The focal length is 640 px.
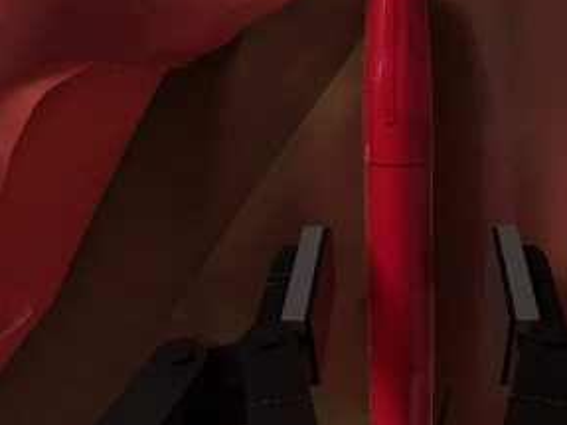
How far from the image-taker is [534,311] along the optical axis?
0.13m

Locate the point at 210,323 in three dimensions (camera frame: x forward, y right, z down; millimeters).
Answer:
(200, -23, 34)

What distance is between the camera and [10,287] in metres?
0.18

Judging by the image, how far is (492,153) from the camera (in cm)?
17.6

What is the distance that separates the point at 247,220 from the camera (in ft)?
0.63

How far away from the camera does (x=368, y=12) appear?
0.16 meters

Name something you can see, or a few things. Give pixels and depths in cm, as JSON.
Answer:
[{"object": "red marker pen", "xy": [392, 303], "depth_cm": 17.0}]

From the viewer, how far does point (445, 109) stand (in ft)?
0.58

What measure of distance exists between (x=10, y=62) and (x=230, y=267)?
9.0 centimetres

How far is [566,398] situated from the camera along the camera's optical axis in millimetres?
109

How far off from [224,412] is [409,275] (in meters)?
0.06

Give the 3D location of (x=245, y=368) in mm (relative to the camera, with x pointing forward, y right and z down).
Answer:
(127, -8, 31)

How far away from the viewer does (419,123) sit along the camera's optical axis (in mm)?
162
